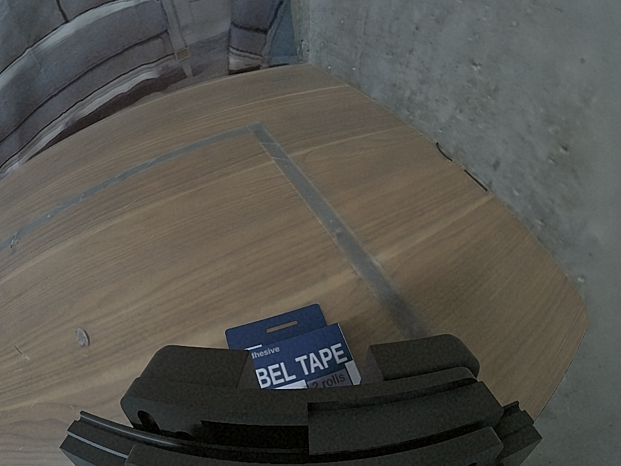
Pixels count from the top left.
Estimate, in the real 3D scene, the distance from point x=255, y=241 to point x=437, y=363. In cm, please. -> 22.1 centimetres.
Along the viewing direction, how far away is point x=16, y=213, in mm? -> 260 millimetres.
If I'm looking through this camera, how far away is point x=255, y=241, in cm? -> 24.8 centimetres.
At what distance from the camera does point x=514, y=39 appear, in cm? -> 18.5 centimetres.
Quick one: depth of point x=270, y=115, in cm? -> 39.3 centimetres.
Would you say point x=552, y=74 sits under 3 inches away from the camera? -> No.
